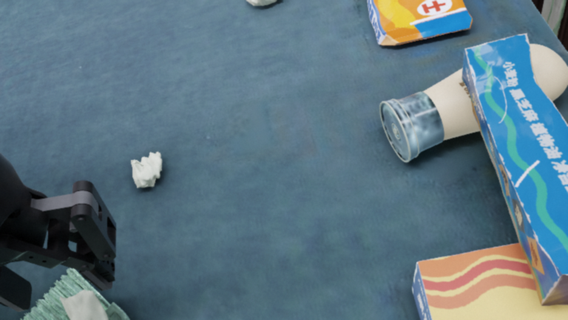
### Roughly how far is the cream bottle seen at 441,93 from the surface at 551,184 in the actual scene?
13.9 cm

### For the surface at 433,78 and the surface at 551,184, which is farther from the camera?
the surface at 433,78

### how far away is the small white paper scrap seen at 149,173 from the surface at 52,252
18.9 cm

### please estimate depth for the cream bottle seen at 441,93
46.9 cm

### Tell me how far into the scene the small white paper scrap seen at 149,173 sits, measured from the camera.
52.4 cm

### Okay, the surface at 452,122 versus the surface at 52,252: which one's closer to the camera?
the surface at 52,252

